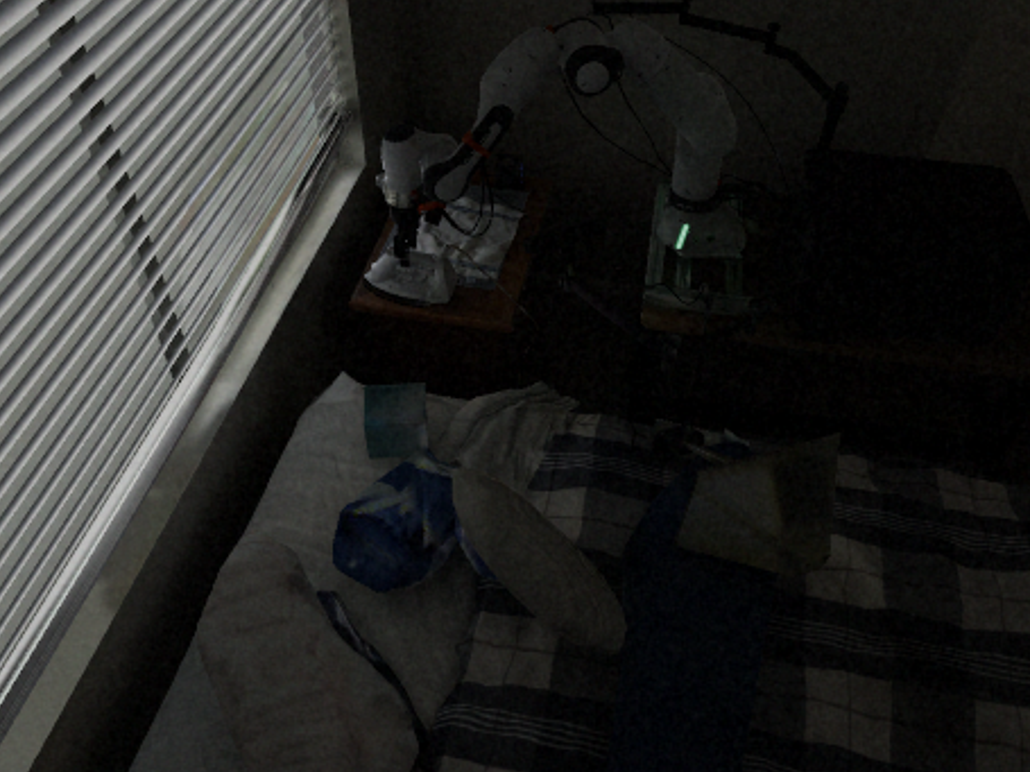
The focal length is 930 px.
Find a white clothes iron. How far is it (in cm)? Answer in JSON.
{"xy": [426, 288], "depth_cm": 233.4}
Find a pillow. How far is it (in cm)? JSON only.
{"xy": [535, 562], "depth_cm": 144.9}
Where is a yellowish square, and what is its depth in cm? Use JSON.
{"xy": [725, 505], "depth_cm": 159.6}
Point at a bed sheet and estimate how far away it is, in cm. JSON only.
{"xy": [499, 440], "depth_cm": 200.4}
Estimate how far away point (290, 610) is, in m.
1.556
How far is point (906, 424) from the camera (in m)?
3.005
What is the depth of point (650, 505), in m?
1.864
